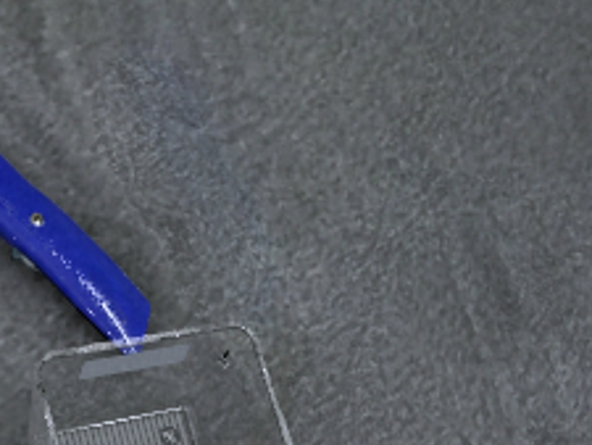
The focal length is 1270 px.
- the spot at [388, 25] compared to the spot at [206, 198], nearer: the spot at [206, 198]
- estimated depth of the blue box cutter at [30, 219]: 61.1 cm
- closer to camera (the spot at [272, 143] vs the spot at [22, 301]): the spot at [22, 301]
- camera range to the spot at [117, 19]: 70.4 cm
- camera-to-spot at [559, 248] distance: 73.6 cm
